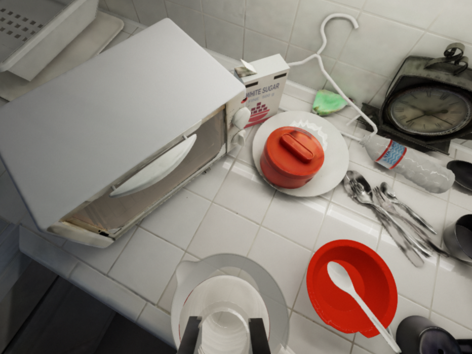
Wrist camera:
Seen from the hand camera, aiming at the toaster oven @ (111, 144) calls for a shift up.
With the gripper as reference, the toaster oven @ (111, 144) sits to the left.
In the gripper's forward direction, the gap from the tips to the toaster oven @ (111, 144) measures 0.222 m.
